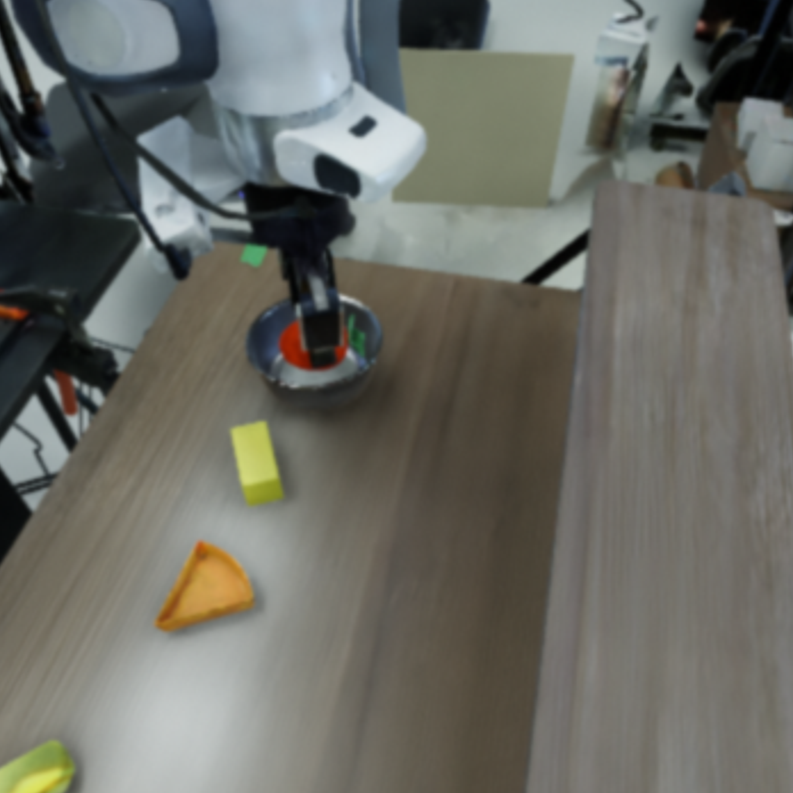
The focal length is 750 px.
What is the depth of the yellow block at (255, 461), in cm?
61.7
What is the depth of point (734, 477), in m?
0.458
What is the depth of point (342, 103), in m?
0.452
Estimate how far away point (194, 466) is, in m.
0.630
